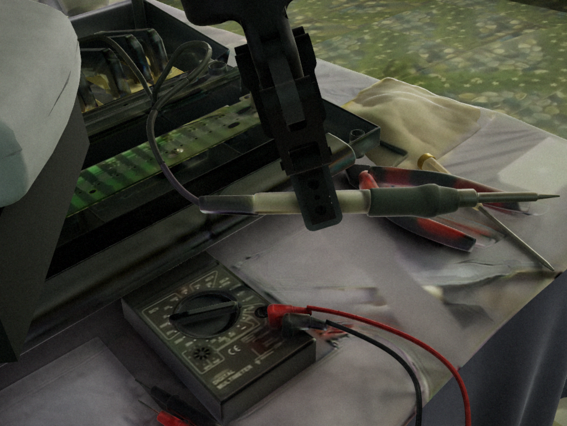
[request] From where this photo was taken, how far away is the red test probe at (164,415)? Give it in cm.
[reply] It's about 34.3cm away.
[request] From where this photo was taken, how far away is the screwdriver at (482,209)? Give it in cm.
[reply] It's about 47.2cm away.
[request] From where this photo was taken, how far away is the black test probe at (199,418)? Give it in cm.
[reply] It's about 34.0cm away.
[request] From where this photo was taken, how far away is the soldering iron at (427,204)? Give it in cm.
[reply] It's about 38.3cm away.
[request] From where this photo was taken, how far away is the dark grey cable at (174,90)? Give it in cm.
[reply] It's about 40.7cm away.
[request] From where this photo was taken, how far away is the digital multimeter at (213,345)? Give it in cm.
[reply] It's about 36.4cm away.
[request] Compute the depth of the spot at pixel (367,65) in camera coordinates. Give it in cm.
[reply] 227.8cm from the camera.
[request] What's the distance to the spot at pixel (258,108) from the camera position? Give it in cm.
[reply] 34.2cm from the camera.
